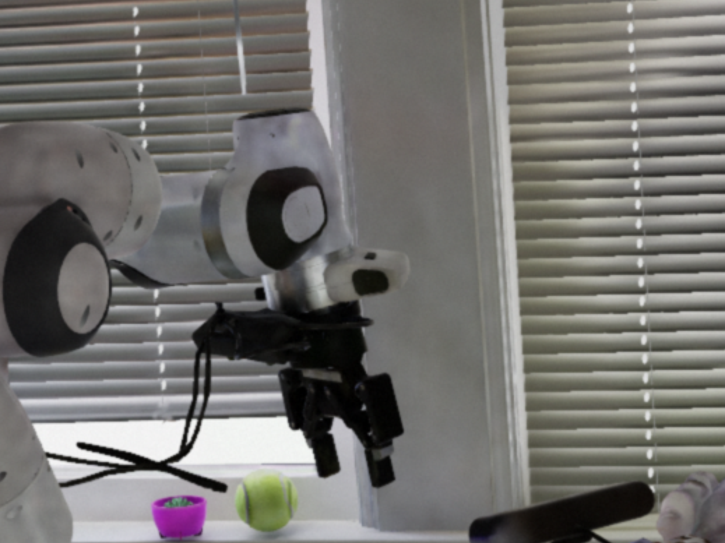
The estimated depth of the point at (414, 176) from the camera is 3.18m.
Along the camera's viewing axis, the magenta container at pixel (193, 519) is 3.26m out.
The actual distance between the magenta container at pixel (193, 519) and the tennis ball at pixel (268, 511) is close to 0.08m.
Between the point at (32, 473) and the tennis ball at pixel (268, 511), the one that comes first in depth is the point at (32, 473).
